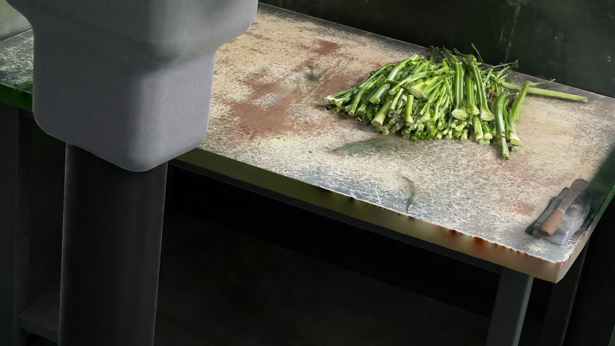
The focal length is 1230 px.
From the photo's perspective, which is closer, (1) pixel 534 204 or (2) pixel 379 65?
(1) pixel 534 204

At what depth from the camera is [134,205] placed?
1.546 metres

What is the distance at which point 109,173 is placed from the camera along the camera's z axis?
1.516 metres

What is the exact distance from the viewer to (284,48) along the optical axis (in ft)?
7.122

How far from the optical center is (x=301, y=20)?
7.606 ft

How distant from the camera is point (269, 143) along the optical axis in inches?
71.32

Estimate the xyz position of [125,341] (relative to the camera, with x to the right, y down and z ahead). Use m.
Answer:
(-0.242, 0.224, 1.637)

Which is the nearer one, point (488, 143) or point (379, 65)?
point (488, 143)

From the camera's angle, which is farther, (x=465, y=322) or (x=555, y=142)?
(x=465, y=322)

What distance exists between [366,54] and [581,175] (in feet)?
1.684

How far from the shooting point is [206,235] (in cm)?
250.4

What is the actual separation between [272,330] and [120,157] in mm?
832

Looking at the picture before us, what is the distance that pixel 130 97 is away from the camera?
56.30 inches

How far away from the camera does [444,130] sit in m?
1.901

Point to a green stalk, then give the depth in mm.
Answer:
[405, 63], 2016 mm

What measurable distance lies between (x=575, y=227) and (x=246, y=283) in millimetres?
856

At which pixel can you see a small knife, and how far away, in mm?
(546, 225), 1596 mm

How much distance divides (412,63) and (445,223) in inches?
18.86

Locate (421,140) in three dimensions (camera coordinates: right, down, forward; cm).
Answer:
(17.5, -4.9, 188.8)
